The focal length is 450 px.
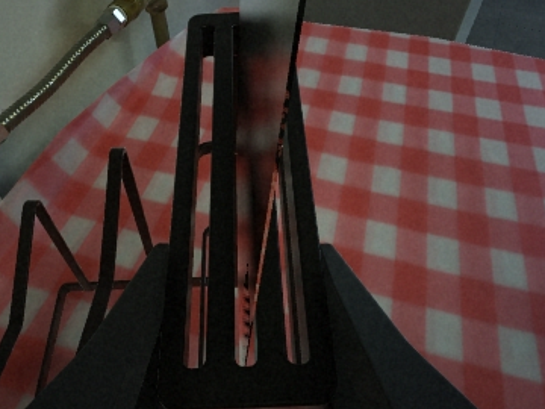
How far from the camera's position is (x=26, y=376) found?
0.298 meters

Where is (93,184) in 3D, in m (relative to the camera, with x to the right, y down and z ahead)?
(-0.172, -0.020, 0.418)

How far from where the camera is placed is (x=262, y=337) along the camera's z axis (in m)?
0.084

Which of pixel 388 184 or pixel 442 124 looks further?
pixel 442 124

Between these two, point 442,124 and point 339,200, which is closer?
point 339,200

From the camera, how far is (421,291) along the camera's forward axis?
368mm

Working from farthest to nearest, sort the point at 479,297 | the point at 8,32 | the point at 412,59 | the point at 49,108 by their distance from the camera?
the point at 412,59 → the point at 49,108 → the point at 8,32 → the point at 479,297

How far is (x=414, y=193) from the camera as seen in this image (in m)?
0.439

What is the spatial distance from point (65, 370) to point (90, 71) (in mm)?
542

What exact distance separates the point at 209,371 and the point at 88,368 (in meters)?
0.025

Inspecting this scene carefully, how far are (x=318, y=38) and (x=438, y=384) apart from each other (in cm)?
61.2

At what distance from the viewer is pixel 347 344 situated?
0.076 metres

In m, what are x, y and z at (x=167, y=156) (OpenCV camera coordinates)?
(-0.107, -0.048, 0.449)

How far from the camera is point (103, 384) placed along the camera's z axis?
0.191ft

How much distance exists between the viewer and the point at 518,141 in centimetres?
49.8

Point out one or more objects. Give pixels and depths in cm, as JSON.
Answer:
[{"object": "brass valve", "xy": [130, 6], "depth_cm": 48.0}, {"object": "flexible metal hose", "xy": [68, 62], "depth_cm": 41.9}]

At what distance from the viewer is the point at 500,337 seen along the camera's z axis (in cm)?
34.7

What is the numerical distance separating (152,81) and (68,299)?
11.54 inches
